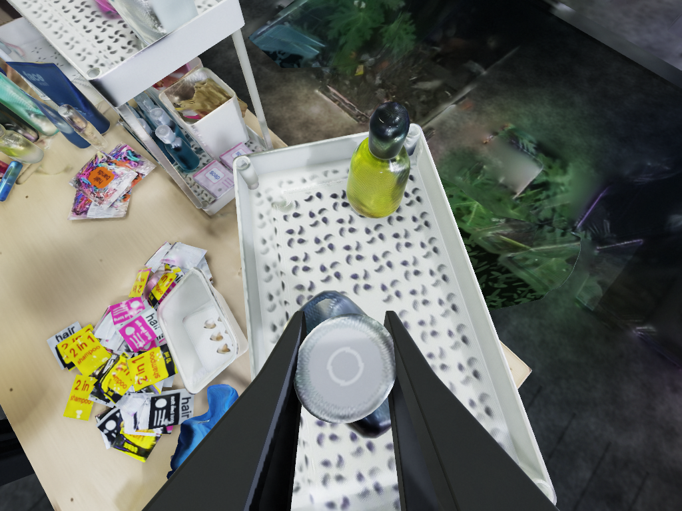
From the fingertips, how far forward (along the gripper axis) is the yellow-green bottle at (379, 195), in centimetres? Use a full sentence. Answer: Looking down the gripper's axis, the fingertips are behind the yellow-green bottle at (379, 195) by 12.8 cm.
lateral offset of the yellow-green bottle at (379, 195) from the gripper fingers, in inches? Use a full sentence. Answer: To line the gripper up with the yellow-green bottle at (379, 195), it needs to move 1.1 in right.
